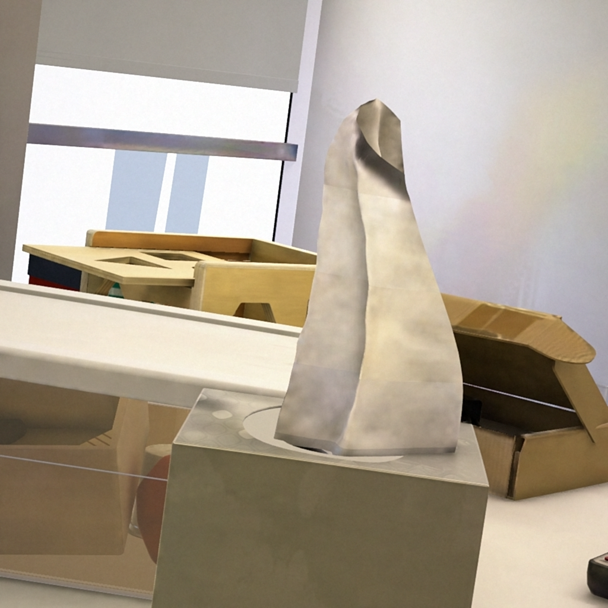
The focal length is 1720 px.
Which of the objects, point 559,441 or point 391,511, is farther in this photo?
point 559,441

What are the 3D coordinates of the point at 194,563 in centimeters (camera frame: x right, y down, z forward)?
(-3.9, 9.1, 60.7)

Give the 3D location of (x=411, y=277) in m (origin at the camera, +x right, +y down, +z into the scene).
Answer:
(0.039, -0.010, 0.625)

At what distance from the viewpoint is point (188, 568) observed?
60.7 centimetres

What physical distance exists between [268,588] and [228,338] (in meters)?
0.316

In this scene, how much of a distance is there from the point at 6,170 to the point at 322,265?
2.027 meters

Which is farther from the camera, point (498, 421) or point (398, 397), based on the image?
point (498, 421)

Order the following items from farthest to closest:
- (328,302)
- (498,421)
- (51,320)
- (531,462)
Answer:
(498,421)
(531,462)
(51,320)
(328,302)

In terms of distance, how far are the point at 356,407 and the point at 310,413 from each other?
0.068 ft

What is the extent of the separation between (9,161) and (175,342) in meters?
1.796

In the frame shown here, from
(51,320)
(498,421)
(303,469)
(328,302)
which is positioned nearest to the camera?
(303,469)

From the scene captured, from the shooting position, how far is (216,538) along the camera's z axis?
0.606m

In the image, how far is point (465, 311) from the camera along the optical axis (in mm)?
1175

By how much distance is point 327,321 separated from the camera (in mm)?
639

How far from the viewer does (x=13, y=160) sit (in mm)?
2617

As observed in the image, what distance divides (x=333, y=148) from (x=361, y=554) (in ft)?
0.503

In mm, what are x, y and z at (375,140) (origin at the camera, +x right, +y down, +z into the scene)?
(28, -63, 669)

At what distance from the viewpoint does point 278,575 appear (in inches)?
23.87

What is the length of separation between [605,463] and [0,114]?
1569mm

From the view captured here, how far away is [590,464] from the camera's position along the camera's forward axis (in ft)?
3.949

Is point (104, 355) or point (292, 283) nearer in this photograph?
point (104, 355)

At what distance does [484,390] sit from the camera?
1.294 m

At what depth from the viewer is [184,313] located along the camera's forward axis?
95.5cm
